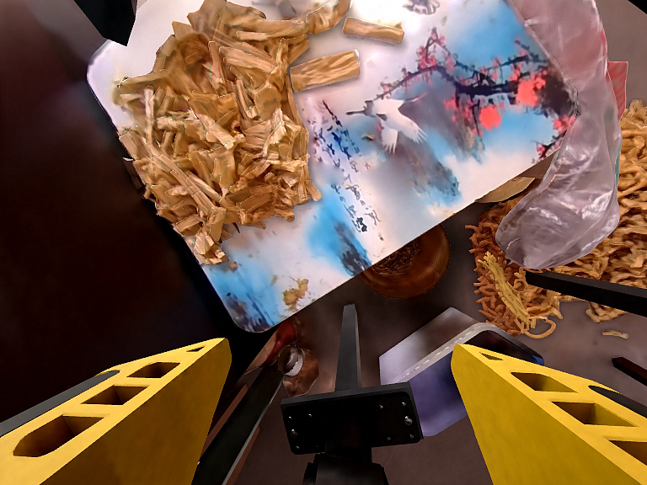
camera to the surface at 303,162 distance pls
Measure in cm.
I'd say 31.4 cm.
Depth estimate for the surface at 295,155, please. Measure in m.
About 0.319 m from the camera.
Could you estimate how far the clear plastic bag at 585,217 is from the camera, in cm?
The depth is 25.6 cm.
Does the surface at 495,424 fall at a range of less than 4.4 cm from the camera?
Nope
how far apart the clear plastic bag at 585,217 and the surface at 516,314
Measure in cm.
About 64.6 cm.
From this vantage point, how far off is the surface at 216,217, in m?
Somewhere near 0.313 m.
